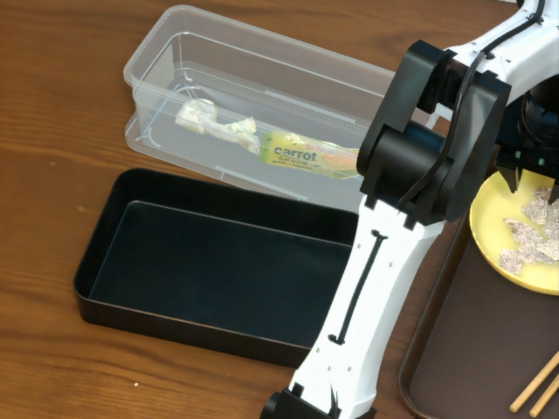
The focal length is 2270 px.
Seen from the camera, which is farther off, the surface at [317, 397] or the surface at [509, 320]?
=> The surface at [509, 320].
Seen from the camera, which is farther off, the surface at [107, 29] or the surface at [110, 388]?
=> The surface at [107, 29].
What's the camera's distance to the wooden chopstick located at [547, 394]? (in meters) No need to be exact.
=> 2.2 m.
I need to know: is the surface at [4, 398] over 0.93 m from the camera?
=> Yes.
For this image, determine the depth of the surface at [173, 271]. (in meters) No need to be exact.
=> 2.3 m.
